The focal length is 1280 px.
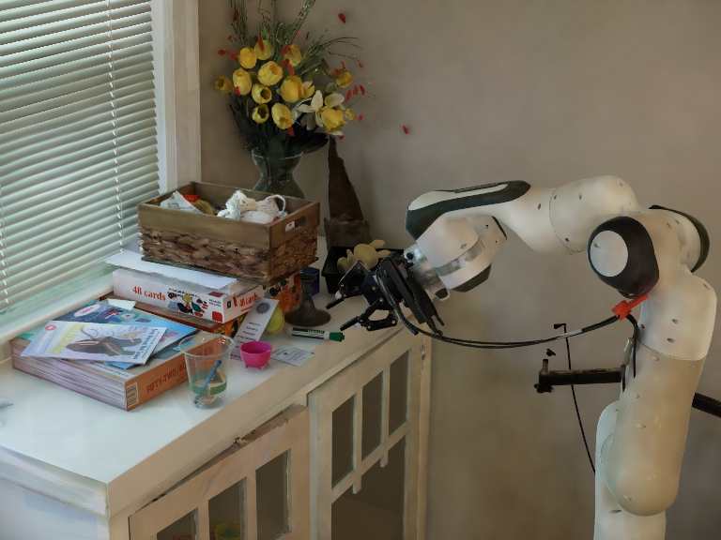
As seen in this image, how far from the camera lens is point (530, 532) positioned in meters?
2.962

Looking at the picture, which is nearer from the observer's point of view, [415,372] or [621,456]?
[621,456]

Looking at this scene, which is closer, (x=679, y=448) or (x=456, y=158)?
(x=679, y=448)

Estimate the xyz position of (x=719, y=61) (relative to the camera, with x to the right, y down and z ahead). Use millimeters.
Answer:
(675, -392, 2405)

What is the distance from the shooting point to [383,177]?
9.451ft

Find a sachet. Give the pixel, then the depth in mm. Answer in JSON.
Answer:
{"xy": [283, 353], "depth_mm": 2393}

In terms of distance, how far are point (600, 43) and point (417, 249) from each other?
0.589 metres

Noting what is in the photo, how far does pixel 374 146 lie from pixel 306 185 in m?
0.217

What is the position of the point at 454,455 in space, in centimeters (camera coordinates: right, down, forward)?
(22.1, 43.5, 300.4)

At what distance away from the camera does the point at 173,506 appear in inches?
84.74

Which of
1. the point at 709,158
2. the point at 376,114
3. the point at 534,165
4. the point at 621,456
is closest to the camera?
the point at 621,456

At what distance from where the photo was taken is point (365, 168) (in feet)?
9.514

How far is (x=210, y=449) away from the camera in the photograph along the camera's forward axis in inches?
87.23

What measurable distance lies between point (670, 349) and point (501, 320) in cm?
96.2

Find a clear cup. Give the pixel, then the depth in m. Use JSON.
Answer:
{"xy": [212, 383], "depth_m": 2.163}

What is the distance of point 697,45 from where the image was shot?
241.8cm

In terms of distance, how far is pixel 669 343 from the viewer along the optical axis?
187.4cm

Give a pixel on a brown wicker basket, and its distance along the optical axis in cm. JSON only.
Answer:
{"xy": [233, 254], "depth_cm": 239.9}

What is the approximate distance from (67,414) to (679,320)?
1018 millimetres

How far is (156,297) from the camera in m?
2.459
